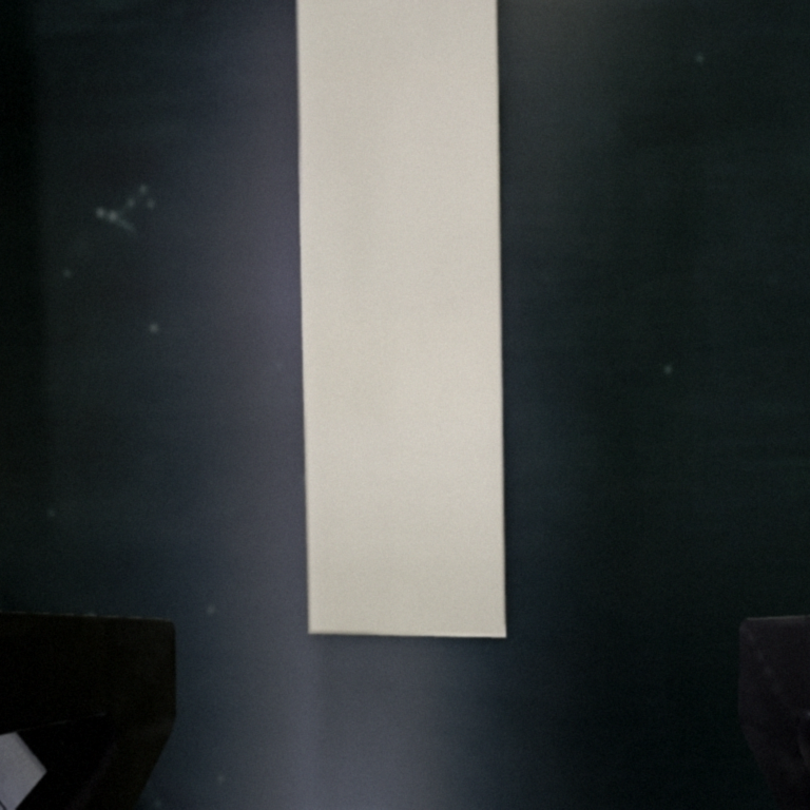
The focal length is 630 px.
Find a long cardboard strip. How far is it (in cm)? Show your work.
Location: (430, 81)
Edge pixels: (301, 319), (501, 317)
Size in the image = √((501 - 301)² + (319 - 317)²) = 200 px
Physical size ≈ 5.1 cm
Distance = focal length × physical size / size in the image = 630 × 5.1 / 200 = 16.1 cm
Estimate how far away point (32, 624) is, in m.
0.057
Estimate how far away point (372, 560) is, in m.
0.164
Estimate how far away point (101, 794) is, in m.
0.067
